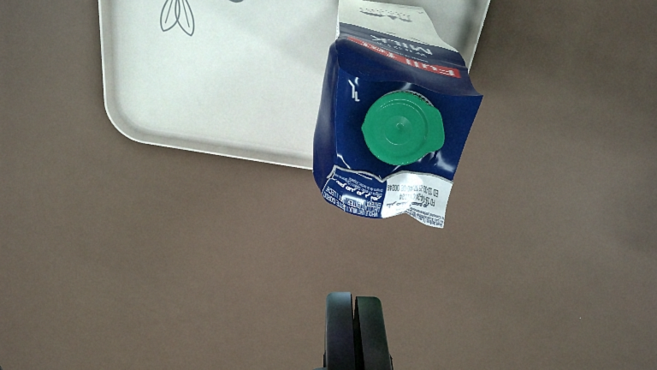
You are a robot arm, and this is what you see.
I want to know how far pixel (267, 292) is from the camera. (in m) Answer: 0.521
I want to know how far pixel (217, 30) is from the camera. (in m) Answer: 0.393
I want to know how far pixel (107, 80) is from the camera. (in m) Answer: 0.403
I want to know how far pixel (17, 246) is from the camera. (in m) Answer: 0.503
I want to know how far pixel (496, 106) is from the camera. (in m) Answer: 0.418
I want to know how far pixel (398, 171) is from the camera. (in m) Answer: 0.226
